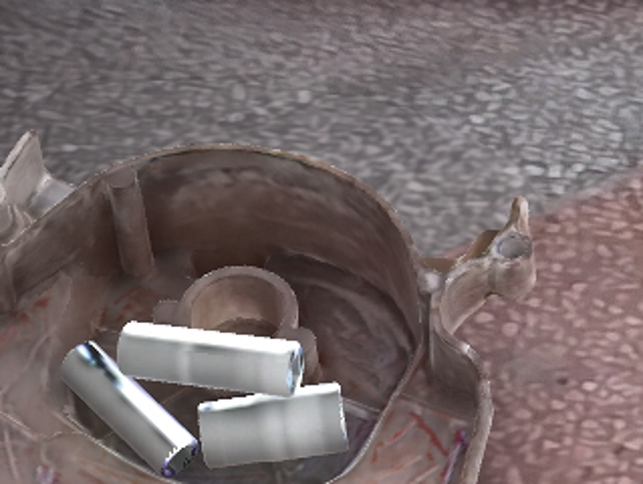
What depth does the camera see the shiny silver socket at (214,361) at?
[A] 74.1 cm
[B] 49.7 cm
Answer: [A] 74.1 cm
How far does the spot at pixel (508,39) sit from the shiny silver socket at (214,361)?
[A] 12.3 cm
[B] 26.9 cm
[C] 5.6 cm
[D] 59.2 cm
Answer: [B] 26.9 cm
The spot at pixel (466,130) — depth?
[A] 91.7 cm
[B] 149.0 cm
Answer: [A] 91.7 cm
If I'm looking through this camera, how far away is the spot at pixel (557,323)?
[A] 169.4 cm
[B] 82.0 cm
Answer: [B] 82.0 cm
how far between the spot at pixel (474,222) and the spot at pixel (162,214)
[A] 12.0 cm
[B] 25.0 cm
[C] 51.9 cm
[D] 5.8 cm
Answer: [A] 12.0 cm
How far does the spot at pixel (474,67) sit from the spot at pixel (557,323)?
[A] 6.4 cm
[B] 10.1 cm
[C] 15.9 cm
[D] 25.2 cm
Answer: [C] 15.9 cm
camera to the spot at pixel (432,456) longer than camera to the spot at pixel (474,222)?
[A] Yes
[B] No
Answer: [B] No
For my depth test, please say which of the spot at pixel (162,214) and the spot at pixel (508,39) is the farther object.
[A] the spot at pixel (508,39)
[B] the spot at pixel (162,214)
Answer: [A] the spot at pixel (508,39)
